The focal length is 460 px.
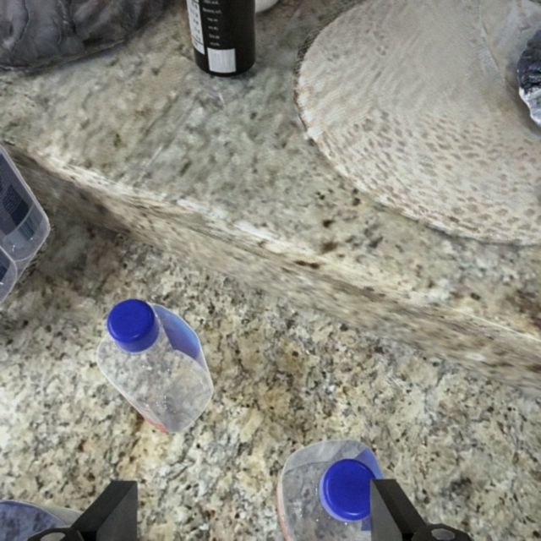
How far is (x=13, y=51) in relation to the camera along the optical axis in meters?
0.45

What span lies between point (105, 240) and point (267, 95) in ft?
0.79

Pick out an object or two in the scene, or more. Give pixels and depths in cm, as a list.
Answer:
- blue capped water bottle (188, 389): 34.3 cm

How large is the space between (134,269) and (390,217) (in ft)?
0.91

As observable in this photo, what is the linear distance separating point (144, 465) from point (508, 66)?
1.806 feet

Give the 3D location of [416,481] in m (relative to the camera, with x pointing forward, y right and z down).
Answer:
(0.403, 0.128, 0.185)

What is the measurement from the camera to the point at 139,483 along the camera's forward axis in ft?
1.30

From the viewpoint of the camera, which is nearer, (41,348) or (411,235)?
(411,235)

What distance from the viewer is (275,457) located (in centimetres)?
41.1

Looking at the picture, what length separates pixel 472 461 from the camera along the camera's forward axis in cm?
41.2

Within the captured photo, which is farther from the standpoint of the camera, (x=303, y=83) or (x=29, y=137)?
(x=303, y=83)

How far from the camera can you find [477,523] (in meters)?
0.39

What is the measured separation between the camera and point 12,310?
0.48m

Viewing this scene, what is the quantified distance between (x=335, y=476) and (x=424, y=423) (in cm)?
22.4

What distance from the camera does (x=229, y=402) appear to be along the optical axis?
1.425ft

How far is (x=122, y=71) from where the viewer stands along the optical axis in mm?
489

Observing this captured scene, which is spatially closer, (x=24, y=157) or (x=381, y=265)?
(x=381, y=265)

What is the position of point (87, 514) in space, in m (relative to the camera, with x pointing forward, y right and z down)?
(0.118, -0.047, 0.063)
